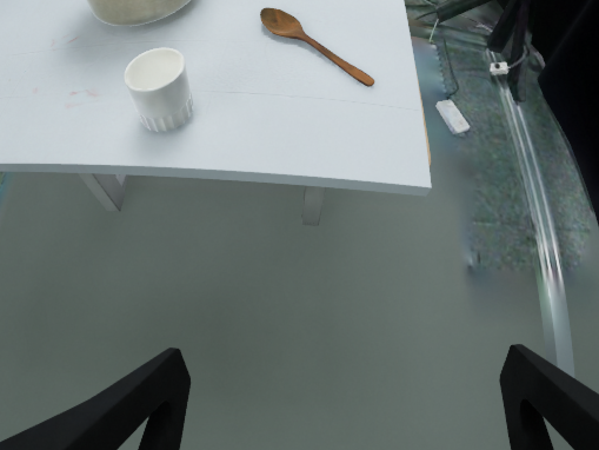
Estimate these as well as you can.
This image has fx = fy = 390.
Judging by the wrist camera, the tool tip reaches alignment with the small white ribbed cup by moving up.
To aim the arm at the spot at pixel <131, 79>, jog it 217mm left and 63mm up.
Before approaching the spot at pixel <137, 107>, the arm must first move 210mm left and 34mm up.
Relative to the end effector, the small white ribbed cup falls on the left.
